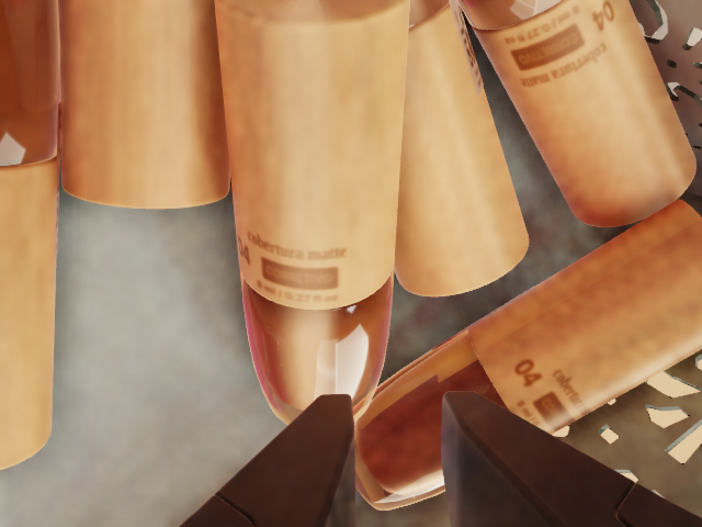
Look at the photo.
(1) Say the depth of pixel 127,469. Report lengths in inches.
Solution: 6.8in.
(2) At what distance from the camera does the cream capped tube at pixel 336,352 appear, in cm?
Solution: 14.5cm, roughly.
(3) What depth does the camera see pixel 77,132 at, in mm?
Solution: That's 128mm.
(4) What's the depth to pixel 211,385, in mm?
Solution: It's about 174mm away.
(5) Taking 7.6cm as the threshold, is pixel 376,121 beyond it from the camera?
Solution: Yes
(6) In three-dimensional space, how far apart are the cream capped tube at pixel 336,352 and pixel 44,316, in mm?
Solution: Looks like 49mm.
